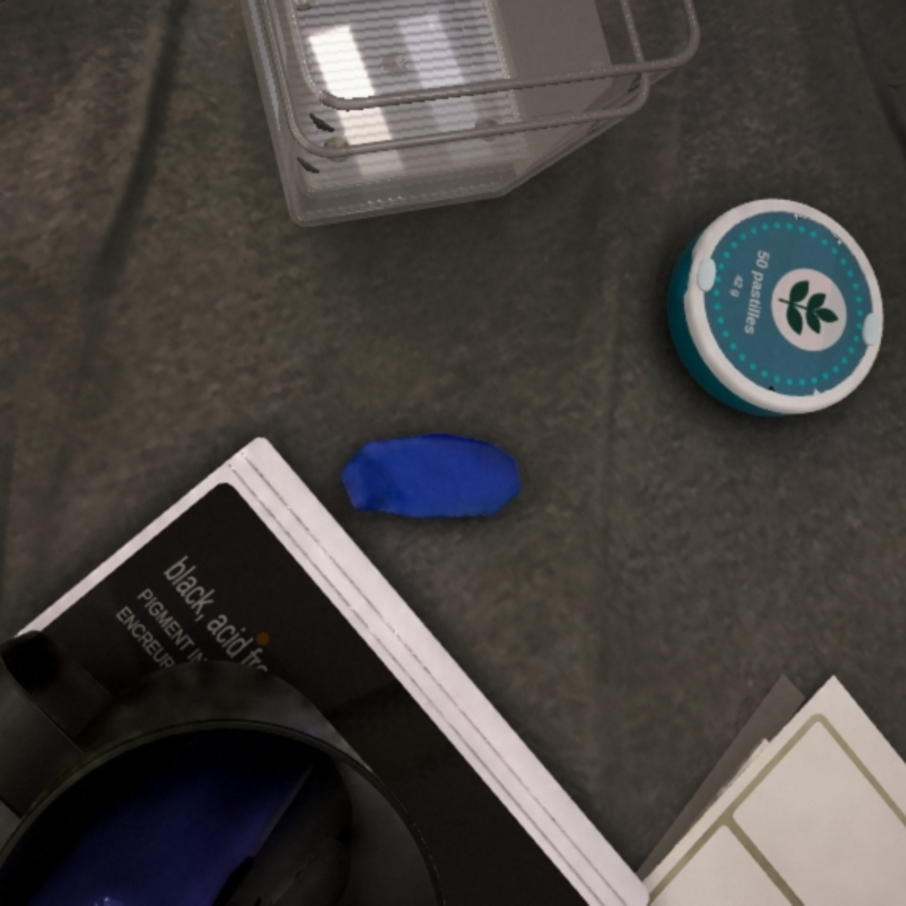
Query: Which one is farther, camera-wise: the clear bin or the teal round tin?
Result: the teal round tin
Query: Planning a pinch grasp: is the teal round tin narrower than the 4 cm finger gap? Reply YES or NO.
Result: NO
